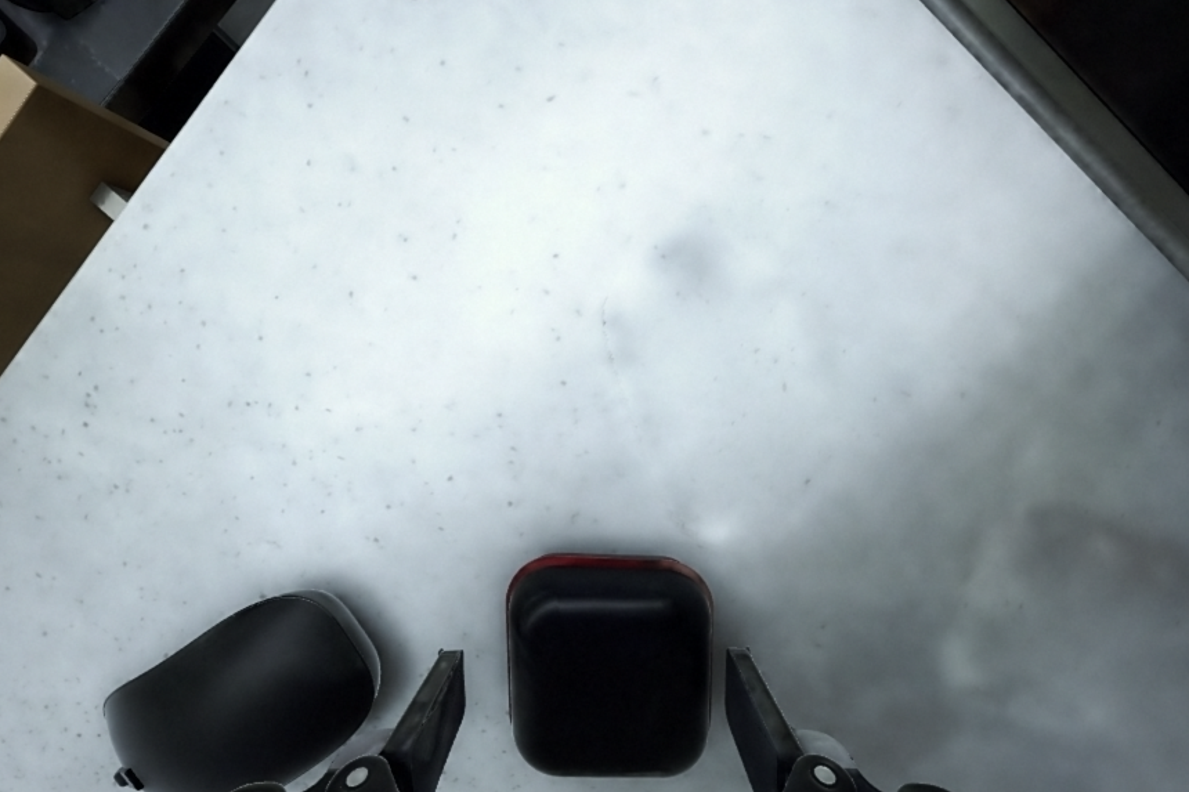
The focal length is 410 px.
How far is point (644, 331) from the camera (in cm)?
14.9
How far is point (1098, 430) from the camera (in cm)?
15.0
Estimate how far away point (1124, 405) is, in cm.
14.9
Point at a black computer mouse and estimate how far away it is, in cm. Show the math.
Pixel: (252, 693)
Opposite edges: (196, 638), (289, 783)
Span in the image = sqrt((289 - 196)**2 + (783 - 638)**2) = 172 px
True span ~ 6.0 cm
Depth = focal length * true span / span in the image = 410 * 6.0 / 172 = 14.3 cm
